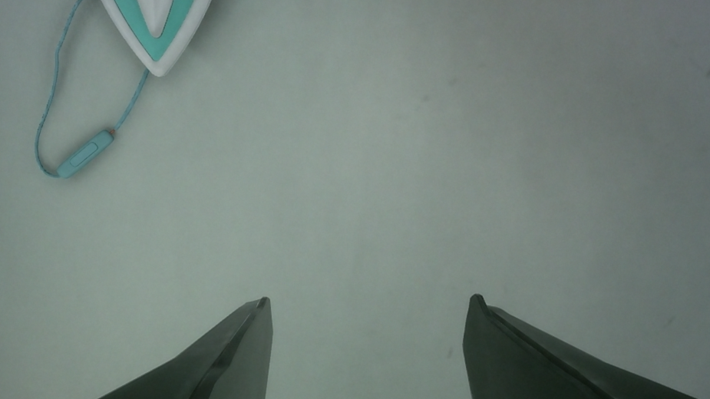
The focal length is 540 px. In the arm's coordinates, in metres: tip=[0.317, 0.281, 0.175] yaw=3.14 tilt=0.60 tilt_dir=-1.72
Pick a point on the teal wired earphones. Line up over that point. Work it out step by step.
Teal wired earphones: pixel (93, 150)
Where the gripper would land: (318, 197)
Error right in the image: about -0.098 m
Error up in the image: about 0.023 m
Image right, in the arm's axes = (cos(yaw), sin(yaw)) = (cos(3.14), sin(3.14)) = (-1.000, 0.002)
Image up, in the arm's axes = (-sin(yaw), cos(yaw)) = (-0.002, -1.000)
Move = error right * image right + error up * image up = -0.098 * (-1.000, 0.002) + 0.023 * (-0.002, -1.000) = (0.098, -0.023) m
New position = tip + move = (0.317, 0.281) + (0.098, -0.023) = (0.415, 0.258) m
Distance to move = sqrt(0.098^2 + (-0.023)^2) = 0.101 m
Lined up to begin with (within 0.02 m)? 0.101 >= 0.02, so no
